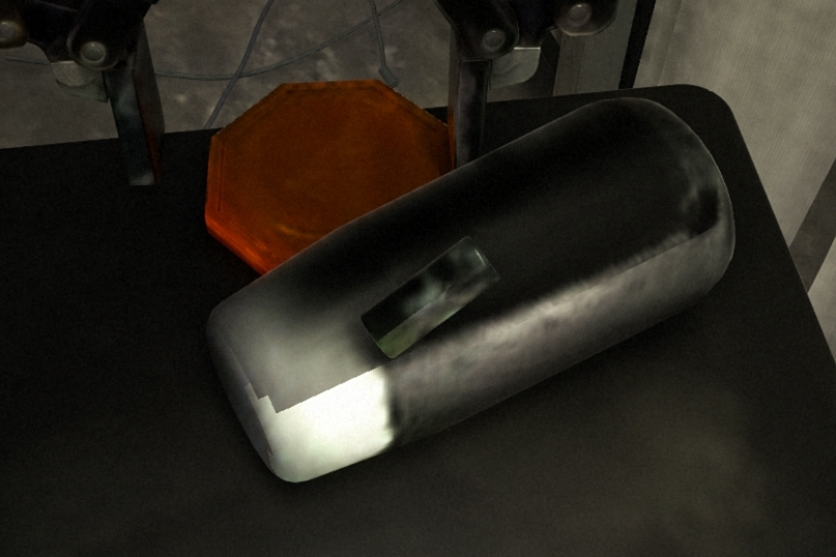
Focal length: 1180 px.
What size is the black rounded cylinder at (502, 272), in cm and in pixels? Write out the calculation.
Physical size: about 11.2 cm
Opposite edges: (233, 407), (716, 166)
Apparent size = sqrt((716 - 233)^2 + (407 - 166)^2) = 540 px
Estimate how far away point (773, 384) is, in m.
0.275
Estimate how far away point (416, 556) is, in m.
0.250
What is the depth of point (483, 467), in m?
0.262
